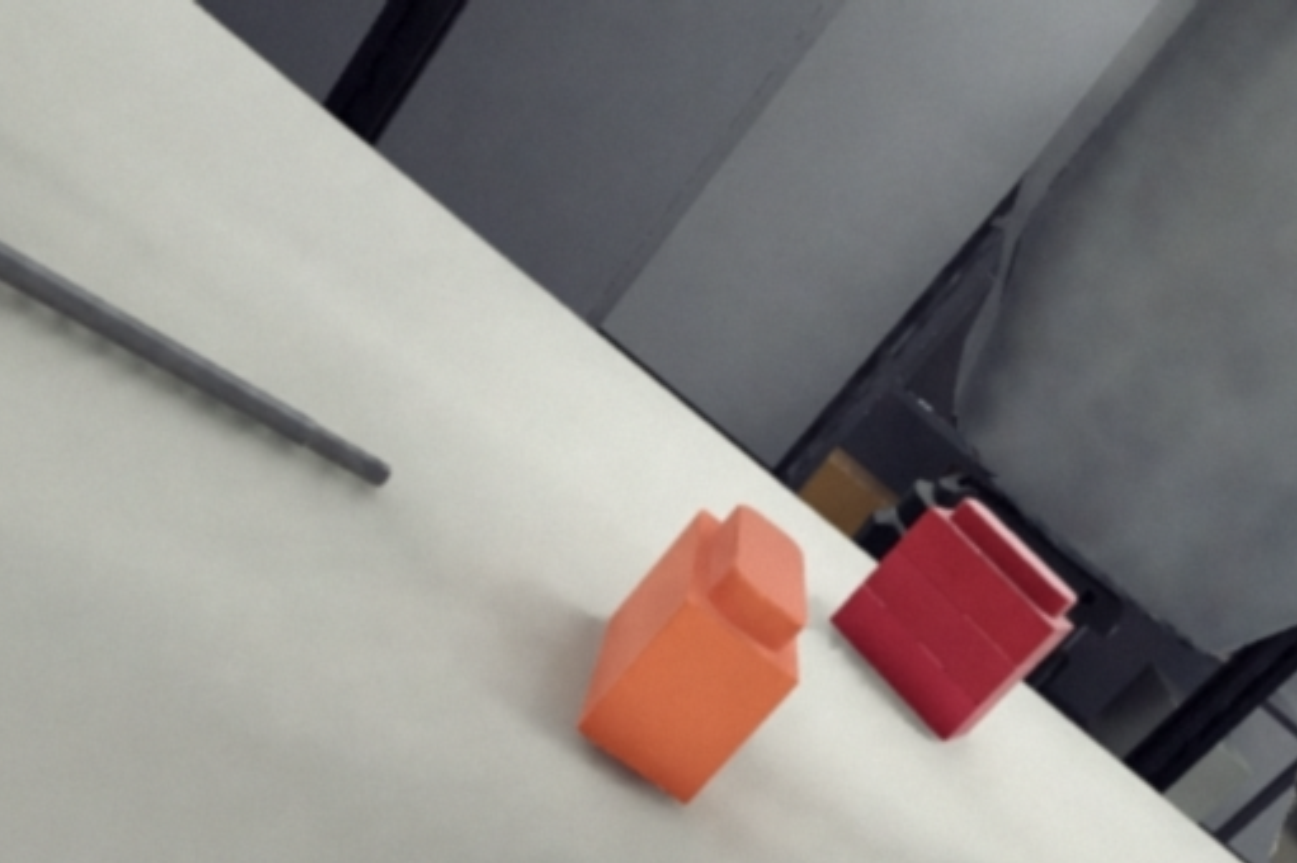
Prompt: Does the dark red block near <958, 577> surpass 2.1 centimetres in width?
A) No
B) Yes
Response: B) Yes

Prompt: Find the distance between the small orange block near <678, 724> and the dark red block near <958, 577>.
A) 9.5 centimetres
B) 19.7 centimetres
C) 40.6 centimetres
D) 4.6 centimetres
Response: A) 9.5 centimetres

